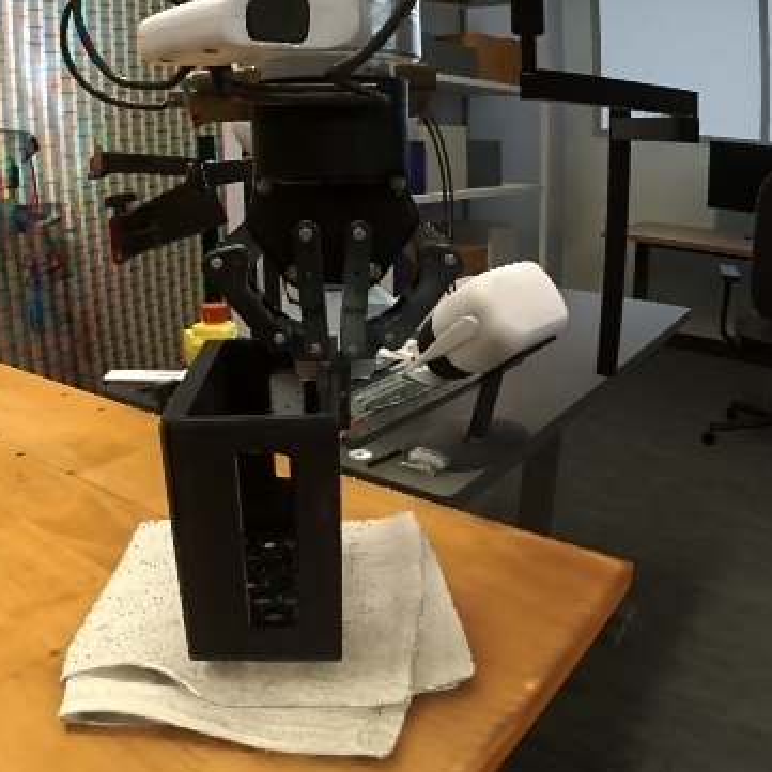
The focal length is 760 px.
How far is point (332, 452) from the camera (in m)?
0.327
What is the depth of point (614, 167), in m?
0.986
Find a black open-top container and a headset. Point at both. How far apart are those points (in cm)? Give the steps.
Black open-top container: at (223, 392), depth ≈ 44.3 cm
Headset: at (499, 302), depth ≈ 72.3 cm
Gap across the image ≈ 26.5 cm
Depth gap = 72.3 − 44.3 = 28.0 cm
Total distance = √(gap across the image² + depth gap²) = √(26.5² + 28.0²) = 38.6 cm
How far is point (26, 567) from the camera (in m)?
0.506
